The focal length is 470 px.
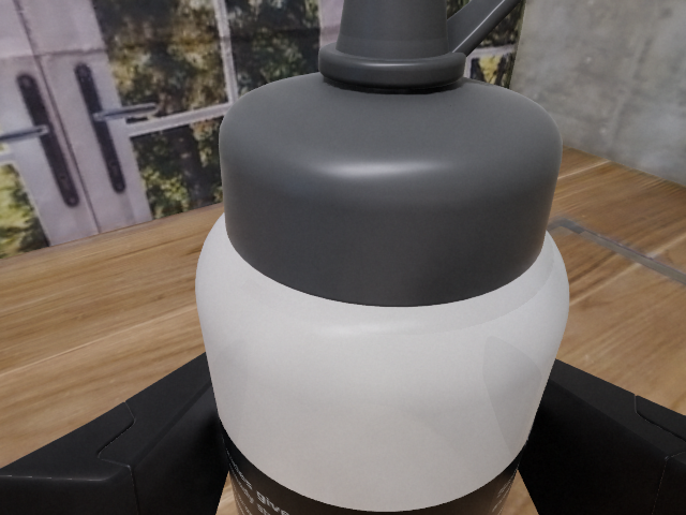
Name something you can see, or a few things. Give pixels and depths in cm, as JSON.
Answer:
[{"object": "white bottle", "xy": [442, 322], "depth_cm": 5.6}]

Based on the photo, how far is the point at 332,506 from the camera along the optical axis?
0.224ft

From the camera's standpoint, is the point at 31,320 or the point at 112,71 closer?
the point at 31,320

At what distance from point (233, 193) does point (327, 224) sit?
16 millimetres

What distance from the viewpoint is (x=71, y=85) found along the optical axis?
0.426 metres

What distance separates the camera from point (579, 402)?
0.073m

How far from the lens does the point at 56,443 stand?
2.36 inches

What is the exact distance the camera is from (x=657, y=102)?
0.630m

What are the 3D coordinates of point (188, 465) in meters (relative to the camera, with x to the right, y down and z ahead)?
(-0.023, 0.031, 0.071)

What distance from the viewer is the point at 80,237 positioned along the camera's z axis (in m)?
0.497

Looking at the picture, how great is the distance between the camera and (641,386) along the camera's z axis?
33.6 centimetres

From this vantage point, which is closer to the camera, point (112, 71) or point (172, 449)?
point (172, 449)

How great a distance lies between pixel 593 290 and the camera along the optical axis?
0.430 metres

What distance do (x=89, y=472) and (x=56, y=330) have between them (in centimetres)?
37.7

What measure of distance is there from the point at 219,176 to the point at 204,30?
157 millimetres

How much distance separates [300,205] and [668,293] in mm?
482

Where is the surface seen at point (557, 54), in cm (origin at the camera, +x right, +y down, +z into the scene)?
(33.1, -31.3, 72.8)

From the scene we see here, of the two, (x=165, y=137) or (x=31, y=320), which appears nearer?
(x=31, y=320)
